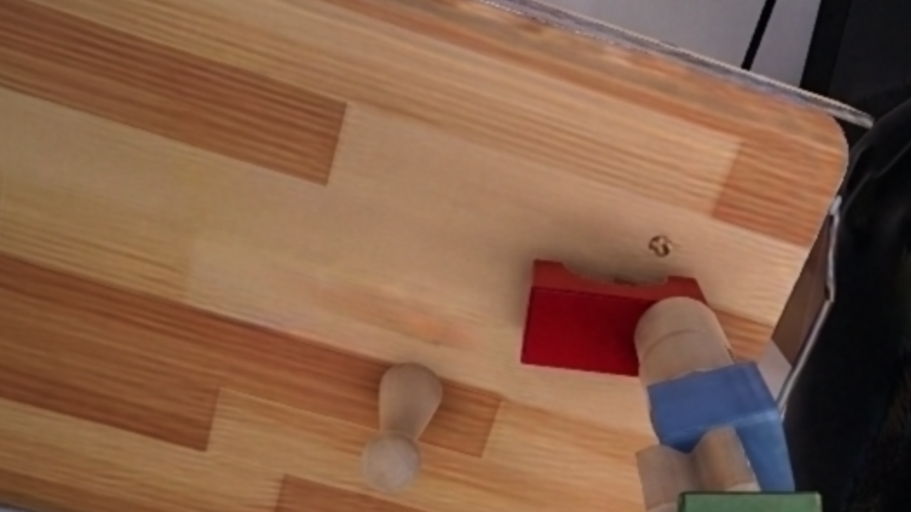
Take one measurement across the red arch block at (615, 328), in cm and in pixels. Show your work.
Actual size ≈ 3.1 cm
Endpoints: (610, 374), (620, 284)
Size in the image = √((620 - 610)² + (374 - 284)²) = 91 px
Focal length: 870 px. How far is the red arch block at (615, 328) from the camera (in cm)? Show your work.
Distance = focal length × actual size / size in the image = 870 × 3.1 / 91 = 29.6 cm
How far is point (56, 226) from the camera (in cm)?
31.2
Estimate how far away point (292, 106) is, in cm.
29.8
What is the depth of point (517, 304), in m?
0.324
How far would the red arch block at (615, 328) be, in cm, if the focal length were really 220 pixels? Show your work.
Distance = focal length × actual size / size in the image = 220 × 3.1 / 91 = 7.5 cm
